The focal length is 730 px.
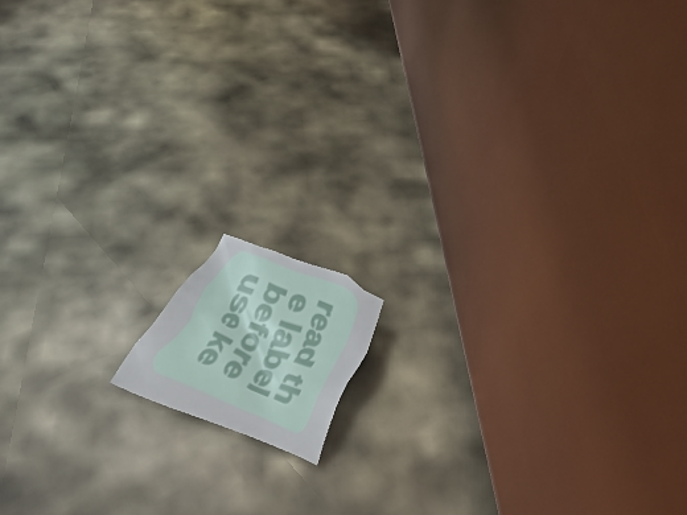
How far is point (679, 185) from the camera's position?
2.83 inches

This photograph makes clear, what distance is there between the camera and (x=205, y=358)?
149 mm

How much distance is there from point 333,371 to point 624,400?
7.1 cm

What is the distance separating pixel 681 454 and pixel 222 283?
108mm

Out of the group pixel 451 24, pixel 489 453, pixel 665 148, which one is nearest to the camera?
pixel 665 148

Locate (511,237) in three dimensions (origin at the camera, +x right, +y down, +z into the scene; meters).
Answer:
(0.028, -0.003, 0.120)

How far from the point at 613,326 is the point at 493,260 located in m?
0.045

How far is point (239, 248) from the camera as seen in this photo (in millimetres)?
165

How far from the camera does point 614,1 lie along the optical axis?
8.4 centimetres

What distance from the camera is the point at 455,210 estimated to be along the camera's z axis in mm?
155

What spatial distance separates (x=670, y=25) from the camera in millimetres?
73

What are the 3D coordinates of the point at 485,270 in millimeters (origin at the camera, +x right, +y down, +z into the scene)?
(26, 2, 135)

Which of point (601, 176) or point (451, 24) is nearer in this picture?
point (601, 176)

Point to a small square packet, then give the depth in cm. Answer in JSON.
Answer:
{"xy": [266, 328], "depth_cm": 15.2}

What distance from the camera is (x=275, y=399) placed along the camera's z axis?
0.473 ft

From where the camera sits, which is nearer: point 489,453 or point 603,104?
point 603,104

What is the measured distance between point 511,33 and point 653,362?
0.063 m

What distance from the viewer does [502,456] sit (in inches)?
5.00
